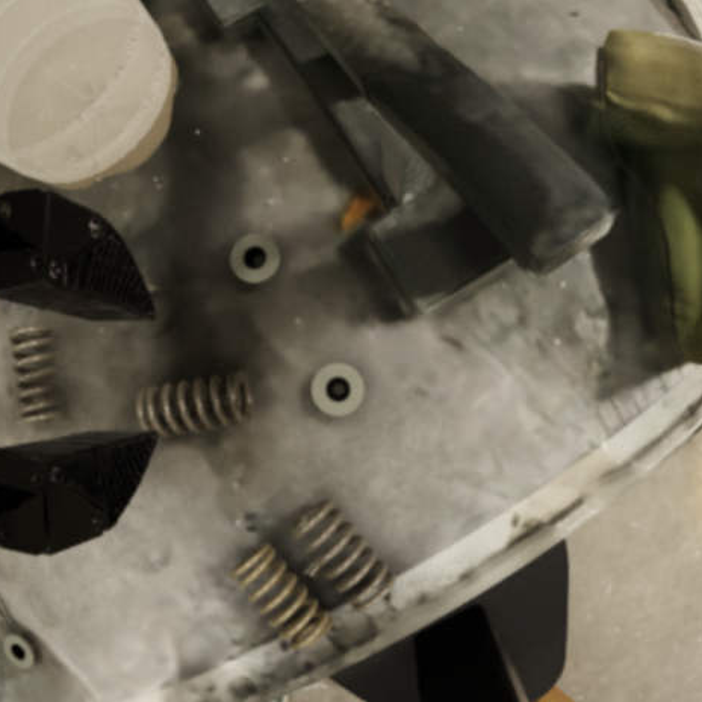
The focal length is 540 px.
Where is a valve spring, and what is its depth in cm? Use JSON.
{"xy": [155, 395], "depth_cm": 26.8}
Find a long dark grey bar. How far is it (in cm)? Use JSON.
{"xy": [422, 108], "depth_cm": 13.6}
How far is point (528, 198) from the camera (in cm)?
11.9
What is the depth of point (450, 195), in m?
0.24
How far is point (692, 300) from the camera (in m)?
0.21
